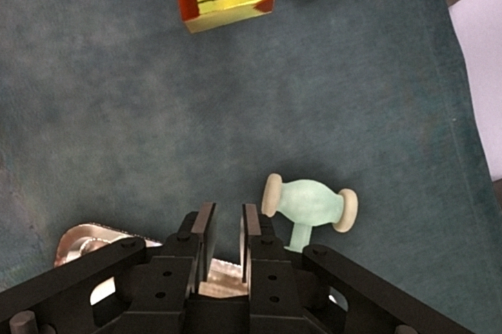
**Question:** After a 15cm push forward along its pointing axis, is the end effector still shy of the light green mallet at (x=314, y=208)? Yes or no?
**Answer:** No.

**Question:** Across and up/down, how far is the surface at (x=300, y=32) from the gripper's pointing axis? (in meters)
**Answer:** right by 0.055, up by 0.108

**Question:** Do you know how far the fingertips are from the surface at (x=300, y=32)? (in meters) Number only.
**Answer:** 0.183

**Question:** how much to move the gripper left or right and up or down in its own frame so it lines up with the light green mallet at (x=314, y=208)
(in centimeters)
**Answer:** right by 6.1, down by 2.0

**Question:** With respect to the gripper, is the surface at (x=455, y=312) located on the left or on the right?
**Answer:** right

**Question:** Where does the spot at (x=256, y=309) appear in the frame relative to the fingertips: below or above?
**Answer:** Below.

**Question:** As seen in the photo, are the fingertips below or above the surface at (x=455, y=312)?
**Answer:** Above.

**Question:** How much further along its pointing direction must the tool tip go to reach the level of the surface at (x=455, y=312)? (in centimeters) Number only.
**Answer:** 9.1

